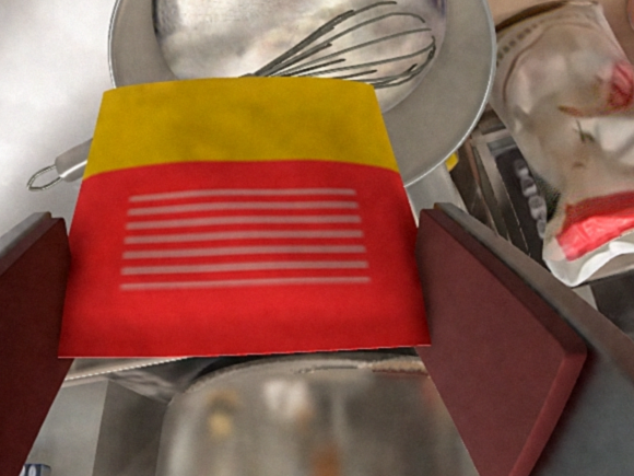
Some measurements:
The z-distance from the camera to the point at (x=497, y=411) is 4.7 centimeters.
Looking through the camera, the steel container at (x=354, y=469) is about 20.3 centimeters away.
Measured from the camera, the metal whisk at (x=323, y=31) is 19.6 centimeters away.
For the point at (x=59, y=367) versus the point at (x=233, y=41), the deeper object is the point at (x=233, y=41).
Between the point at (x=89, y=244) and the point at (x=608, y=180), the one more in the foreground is the point at (x=89, y=244).
